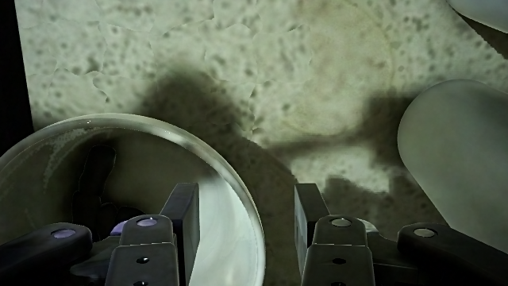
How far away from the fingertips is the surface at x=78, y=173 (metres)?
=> About 0.191 metres.
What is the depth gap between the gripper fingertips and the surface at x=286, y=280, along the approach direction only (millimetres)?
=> 172 millimetres more.
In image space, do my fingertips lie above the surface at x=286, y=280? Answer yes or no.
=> Yes.
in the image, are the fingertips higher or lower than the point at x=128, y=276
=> In the image, the fingertips appear higher than the point at x=128, y=276.
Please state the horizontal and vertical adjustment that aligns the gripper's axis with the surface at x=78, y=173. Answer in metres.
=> Move the gripper 0.113 metres left and 0.031 metres down.
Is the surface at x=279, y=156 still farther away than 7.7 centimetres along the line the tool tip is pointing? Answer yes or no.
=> yes
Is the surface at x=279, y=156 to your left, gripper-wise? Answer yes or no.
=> no
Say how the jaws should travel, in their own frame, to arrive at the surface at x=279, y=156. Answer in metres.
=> In the end effector's own frame, reaching the surface at x=279, y=156 takes a move of 0.020 metres right, 0.022 metres down and 0.161 metres forward.
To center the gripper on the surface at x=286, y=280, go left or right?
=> From what I can see, right.
